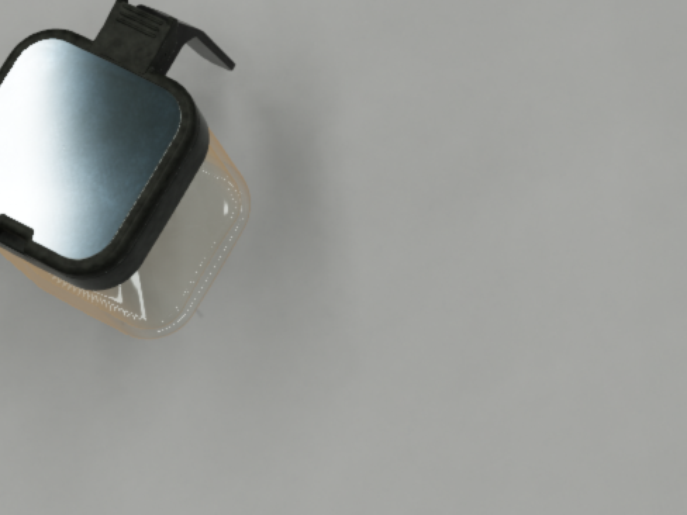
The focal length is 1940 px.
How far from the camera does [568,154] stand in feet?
2.318

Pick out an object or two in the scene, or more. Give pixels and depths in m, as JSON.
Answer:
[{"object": "clear glass jar", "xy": [57, 177], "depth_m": 0.644}]

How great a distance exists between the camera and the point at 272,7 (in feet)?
2.457

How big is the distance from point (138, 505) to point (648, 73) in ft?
0.796

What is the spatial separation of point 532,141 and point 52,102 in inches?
6.97

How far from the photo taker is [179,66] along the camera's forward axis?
749 millimetres

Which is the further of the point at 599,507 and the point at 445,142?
the point at 445,142

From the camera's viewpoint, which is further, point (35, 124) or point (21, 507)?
point (21, 507)

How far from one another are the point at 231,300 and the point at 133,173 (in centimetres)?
9.2

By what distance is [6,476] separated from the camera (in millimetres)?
710

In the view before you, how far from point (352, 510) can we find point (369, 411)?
0.036 metres

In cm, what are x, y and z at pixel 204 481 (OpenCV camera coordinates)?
(-5.0, 8.0, 69.5)

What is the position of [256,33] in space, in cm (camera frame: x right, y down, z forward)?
(-3.3, -8.6, 74.7)

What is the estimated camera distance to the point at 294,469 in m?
0.690

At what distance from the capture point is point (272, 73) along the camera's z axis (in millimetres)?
740

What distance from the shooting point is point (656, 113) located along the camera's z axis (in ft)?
2.311

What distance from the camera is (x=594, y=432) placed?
2.208 feet
